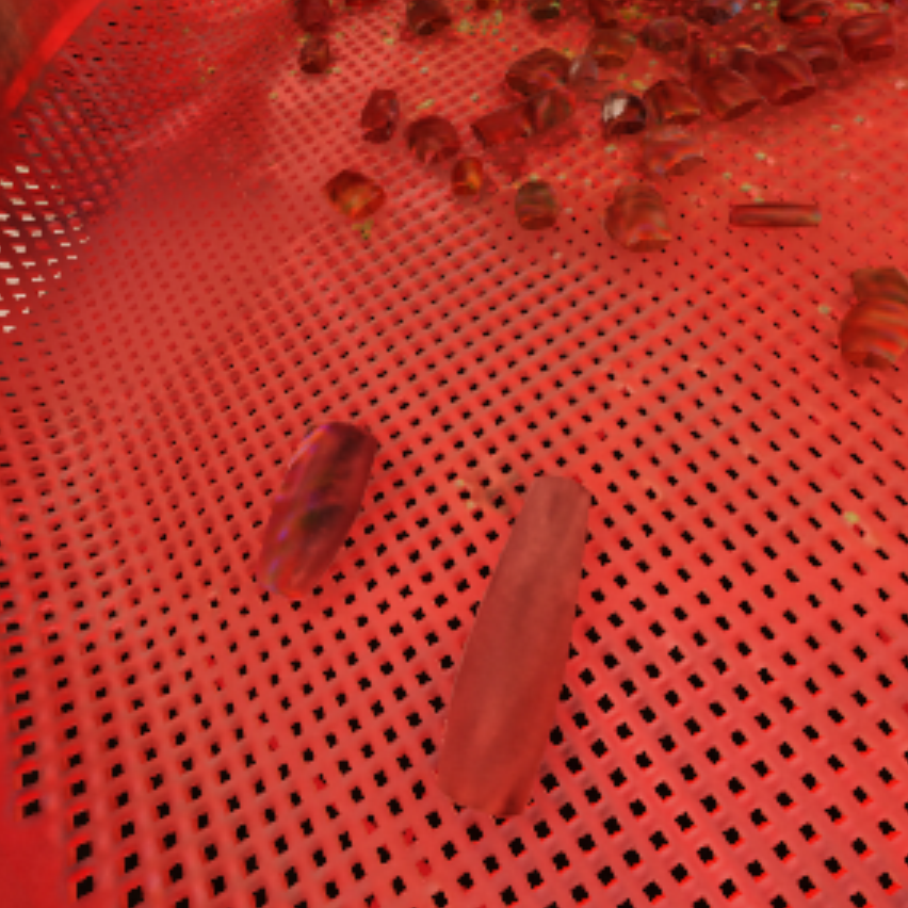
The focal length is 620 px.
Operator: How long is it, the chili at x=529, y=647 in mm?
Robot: 68
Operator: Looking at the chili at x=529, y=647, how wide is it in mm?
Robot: 20
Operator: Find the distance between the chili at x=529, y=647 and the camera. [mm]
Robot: 123
